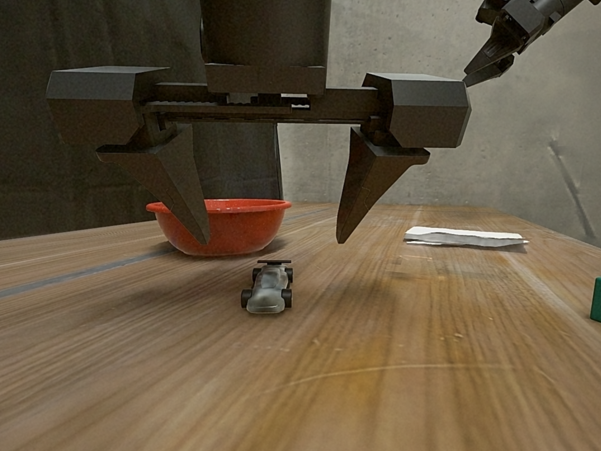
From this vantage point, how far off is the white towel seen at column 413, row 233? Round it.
Approximately 15 inches
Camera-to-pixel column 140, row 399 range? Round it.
Approximately 4 inches
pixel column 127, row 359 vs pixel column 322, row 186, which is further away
Pixel column 322, row 186
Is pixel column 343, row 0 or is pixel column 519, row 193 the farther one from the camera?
Pixel column 343, row 0
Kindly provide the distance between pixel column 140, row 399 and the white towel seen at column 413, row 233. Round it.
Approximately 14 inches
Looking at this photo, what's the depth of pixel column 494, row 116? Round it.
Approximately 37 inches
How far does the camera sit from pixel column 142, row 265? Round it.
Approximately 11 inches
